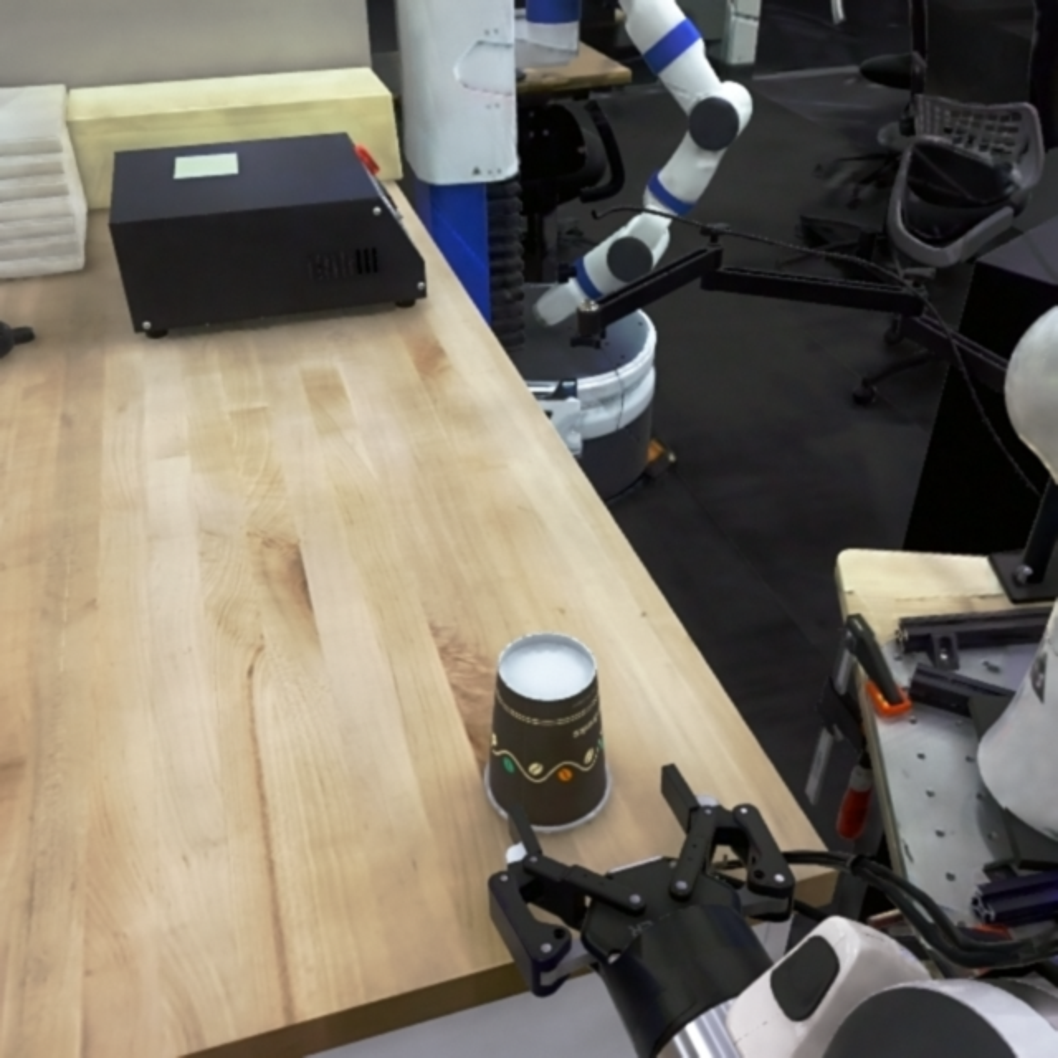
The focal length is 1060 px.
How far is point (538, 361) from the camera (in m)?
2.328
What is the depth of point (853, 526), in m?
2.438
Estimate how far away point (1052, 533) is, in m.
1.036
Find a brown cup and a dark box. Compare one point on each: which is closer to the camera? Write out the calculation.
Brown cup: pixel (566, 769), depth ~ 65.6 cm
Dark box: pixel (265, 227), depth ~ 121.7 cm
Depths: 65.6 < 121.7
Closer: brown cup
